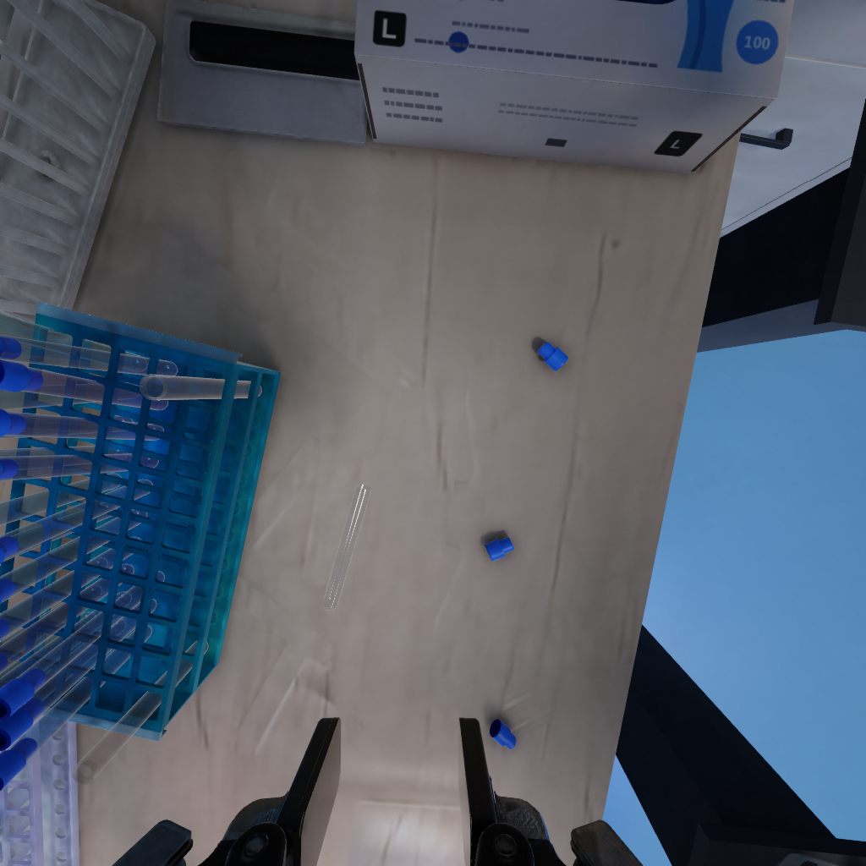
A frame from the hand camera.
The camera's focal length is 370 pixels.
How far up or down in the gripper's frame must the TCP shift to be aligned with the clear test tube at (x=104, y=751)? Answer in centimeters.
Down: 6.1 cm
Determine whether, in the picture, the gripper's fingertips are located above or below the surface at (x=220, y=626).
Below
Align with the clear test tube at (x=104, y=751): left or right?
Left
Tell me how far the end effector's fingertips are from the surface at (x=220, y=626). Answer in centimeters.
About 22.8 cm
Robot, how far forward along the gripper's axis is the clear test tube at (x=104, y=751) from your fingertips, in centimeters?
About 7.6 cm
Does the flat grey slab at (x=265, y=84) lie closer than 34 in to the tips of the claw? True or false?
True
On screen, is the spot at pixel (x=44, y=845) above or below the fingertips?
Below
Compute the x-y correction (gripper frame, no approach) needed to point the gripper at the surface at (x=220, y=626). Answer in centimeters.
Left: 15.5 cm / down: 3.6 cm
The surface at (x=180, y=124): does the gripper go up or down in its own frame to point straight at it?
Up
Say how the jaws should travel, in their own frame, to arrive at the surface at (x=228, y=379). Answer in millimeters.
Left: 105 mm / up: 140 mm / forward: 76 mm
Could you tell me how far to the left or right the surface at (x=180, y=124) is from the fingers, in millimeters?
Left: 161 mm
